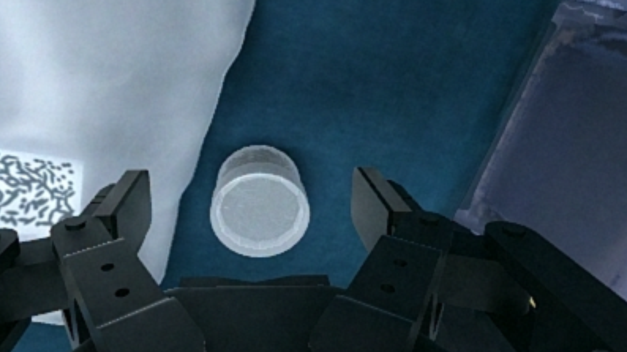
The fingertips lie closer to one of the small clear round container at column 237, row 160 and the spot at column 389, row 133: the small clear round container at column 237, row 160.
Horizontally, the spot at column 46, row 220 is offset from the gripper to the left.
Along where the gripper points, the separation between its tips and the spot at column 46, row 220 is 10 millimetres.
